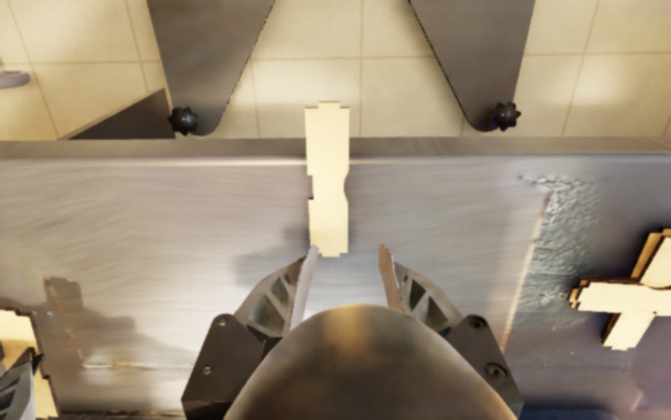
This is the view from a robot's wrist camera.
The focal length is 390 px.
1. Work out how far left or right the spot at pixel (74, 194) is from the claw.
14.7 centimeters to the left, roughly.
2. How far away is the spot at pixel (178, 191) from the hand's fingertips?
About 9.6 centimeters from the spot at pixel (178, 191).
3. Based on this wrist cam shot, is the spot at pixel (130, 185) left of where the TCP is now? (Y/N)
Y.
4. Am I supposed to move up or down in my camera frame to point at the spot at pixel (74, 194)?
Looks like up.
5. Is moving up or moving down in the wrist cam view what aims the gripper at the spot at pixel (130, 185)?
I'd say up.
